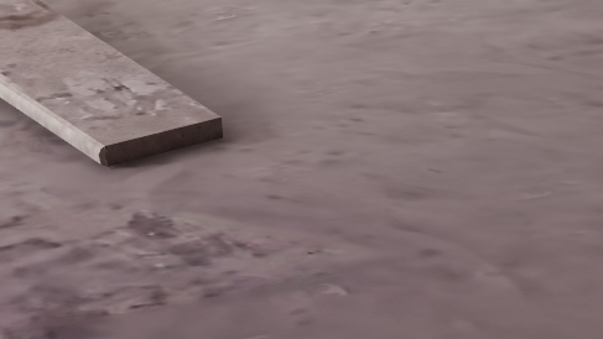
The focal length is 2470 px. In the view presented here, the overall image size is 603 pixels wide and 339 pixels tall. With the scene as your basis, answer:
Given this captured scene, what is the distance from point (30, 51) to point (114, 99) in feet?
0.460

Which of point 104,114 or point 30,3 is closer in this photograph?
point 104,114

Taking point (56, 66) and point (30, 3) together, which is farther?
point (30, 3)

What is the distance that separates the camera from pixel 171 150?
1.699 meters

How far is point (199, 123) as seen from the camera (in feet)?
5.589

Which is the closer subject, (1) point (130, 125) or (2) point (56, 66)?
(1) point (130, 125)

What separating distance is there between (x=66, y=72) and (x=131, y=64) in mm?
49

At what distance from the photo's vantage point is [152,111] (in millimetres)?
1729

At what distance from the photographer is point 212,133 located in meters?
1.711

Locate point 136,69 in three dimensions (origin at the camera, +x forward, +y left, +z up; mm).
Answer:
(1815, 121, 73)

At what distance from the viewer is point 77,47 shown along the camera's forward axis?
187.2cm

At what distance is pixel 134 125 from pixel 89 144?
0.038m

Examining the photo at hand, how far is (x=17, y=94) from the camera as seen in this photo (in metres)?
1.786

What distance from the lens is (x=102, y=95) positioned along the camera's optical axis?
1.767 m

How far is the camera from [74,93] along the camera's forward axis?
1.776m

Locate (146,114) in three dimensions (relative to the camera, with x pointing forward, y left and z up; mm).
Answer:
(1725, 108, 38)

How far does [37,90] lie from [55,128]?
0.063 meters
